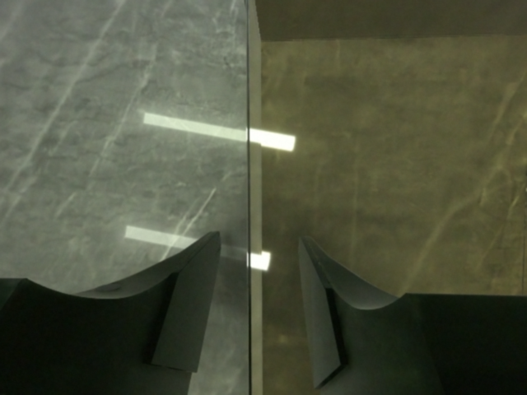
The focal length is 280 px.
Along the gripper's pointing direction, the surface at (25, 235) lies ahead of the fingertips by 1.3 cm.
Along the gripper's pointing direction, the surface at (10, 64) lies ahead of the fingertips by 9.0 cm.
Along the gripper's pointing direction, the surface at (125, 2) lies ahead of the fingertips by 11.5 cm.
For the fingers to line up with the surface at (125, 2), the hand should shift 8.3 cm to the left.
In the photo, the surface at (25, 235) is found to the left of the gripper.
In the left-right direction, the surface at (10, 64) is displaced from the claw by 15.6 cm to the left.
